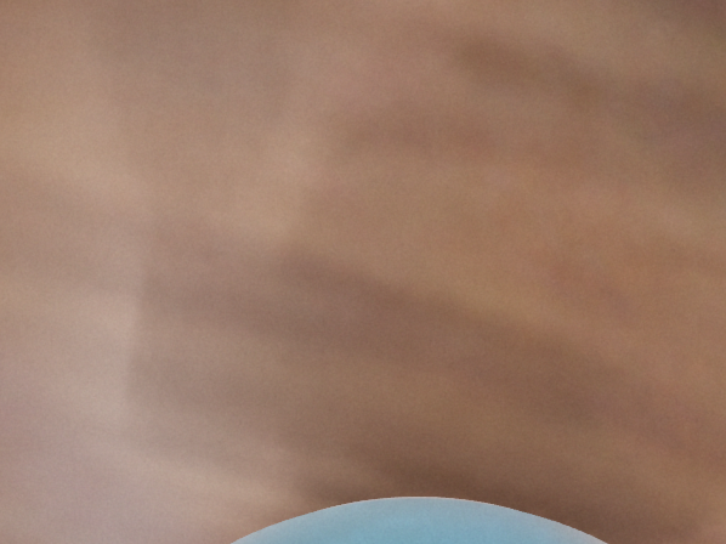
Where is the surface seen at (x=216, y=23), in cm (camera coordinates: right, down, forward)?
(-1.5, -2.6, 8.1)

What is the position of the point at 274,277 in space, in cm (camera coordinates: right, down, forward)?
(-1.0, 0.1, 9.1)

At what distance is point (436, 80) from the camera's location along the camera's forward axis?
81 millimetres

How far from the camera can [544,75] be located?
80 millimetres

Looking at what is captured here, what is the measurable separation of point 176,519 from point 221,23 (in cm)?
6.5

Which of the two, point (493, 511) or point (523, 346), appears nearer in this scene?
point (493, 511)

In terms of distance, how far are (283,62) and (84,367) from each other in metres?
0.045

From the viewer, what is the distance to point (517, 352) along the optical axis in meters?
0.093

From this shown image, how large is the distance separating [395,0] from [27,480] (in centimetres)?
7.7

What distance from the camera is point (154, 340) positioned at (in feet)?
0.310

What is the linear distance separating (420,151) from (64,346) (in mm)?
50

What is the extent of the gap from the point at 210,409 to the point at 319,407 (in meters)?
0.014

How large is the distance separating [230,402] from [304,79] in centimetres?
4.1

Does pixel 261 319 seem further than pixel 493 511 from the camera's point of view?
Yes

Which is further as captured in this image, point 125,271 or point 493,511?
point 125,271

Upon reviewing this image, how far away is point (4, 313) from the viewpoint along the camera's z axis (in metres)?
0.094

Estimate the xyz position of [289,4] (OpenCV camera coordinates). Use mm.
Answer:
(-7, -27, 79)

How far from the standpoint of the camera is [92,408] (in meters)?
0.099

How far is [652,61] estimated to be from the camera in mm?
79

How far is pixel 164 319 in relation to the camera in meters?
0.093

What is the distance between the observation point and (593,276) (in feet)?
0.290
